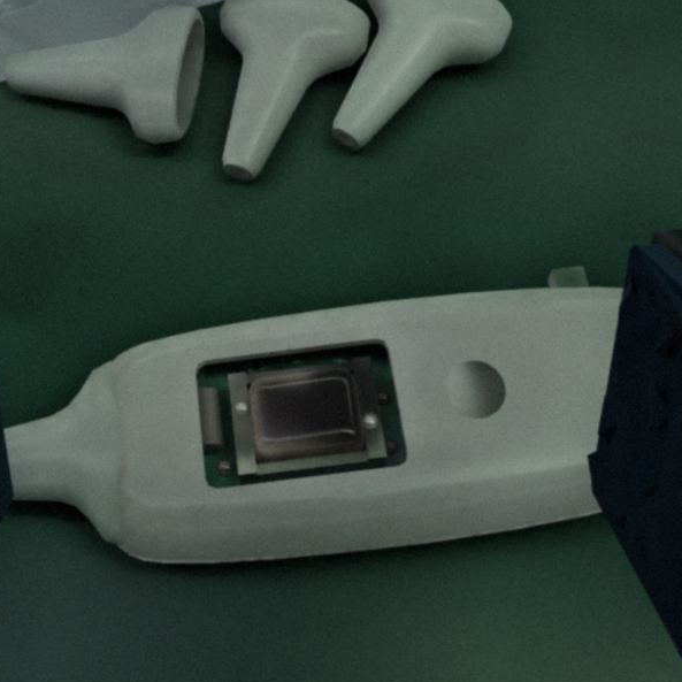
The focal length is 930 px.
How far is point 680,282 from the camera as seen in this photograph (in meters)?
0.07

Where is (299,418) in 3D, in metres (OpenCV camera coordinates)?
(-0.006, 0.010, 0.124)

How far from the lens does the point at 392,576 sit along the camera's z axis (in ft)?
0.44

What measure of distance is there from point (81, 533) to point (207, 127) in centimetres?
7.5

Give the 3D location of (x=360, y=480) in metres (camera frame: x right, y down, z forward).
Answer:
(0.002, 0.018, 0.122)

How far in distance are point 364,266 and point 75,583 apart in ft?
0.22

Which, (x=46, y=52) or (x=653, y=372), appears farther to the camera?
(x=46, y=52)

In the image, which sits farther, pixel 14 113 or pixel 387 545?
pixel 14 113

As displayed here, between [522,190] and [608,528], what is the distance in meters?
0.06

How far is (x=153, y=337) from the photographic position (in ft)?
0.49

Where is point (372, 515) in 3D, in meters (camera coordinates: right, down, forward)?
(0.004, 0.023, 0.122)

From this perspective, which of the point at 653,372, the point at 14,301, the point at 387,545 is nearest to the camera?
the point at 653,372

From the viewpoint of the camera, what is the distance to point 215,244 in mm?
156

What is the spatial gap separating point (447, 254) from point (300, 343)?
0.122ft

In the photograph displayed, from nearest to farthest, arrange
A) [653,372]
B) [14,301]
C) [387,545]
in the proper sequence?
[653,372]
[387,545]
[14,301]

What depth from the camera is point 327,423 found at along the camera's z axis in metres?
0.12

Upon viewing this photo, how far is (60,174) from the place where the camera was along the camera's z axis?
161 mm

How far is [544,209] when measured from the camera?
0.16 metres

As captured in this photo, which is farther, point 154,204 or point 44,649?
point 154,204

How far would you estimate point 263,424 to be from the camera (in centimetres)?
12.4

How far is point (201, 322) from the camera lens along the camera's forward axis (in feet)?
0.49

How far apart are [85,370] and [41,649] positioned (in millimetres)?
43

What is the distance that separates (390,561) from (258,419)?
0.03 metres
